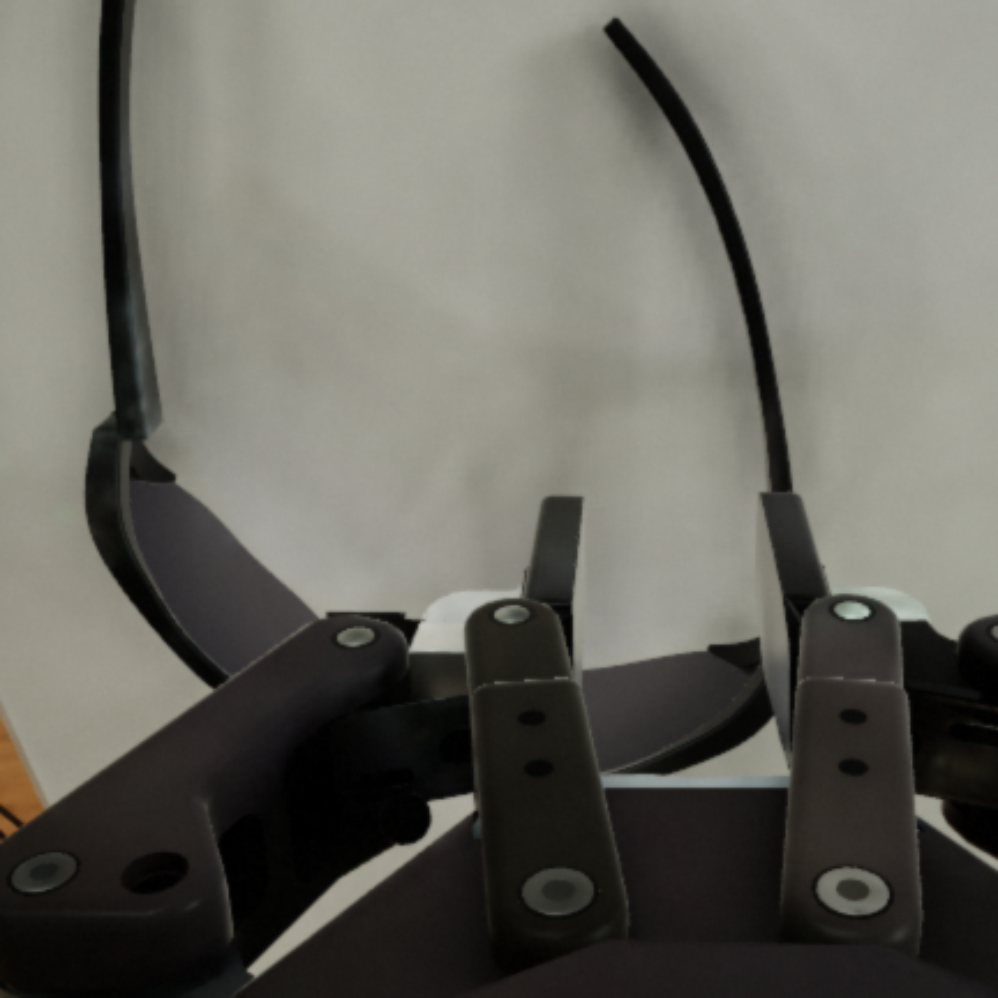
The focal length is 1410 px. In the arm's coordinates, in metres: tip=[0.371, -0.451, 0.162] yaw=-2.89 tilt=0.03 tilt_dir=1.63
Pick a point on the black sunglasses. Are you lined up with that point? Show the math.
Black sunglasses: pixel (213, 615)
Where the gripper would land: (663, 401)
Gap right in the picture ≈ -0.087 m
Gap up in the picture ≈ -0.037 m
Picture right, in the arm's axes = (cos(yaw), sin(yaw)) = (cos(-2.89), sin(-2.89)) = (-0.969, -0.249)
Picture up, in the arm's axes = (-sin(yaw), cos(yaw)) = (0.249, -0.969)
Move = gap right × picture right + gap up × picture up = -0.087 × (-0.969, -0.249) + (-0.037) × (0.249, -0.969) = (0.075, 0.058) m
New position = tip + move = (0.371, -0.451) + (0.075, 0.058) = (0.446, -0.393) m
Length of the move = √(0.075² + 0.058²) = 0.095 m
Lined up (within 0.02 m)? 0.095 ≥ 0.02, so no
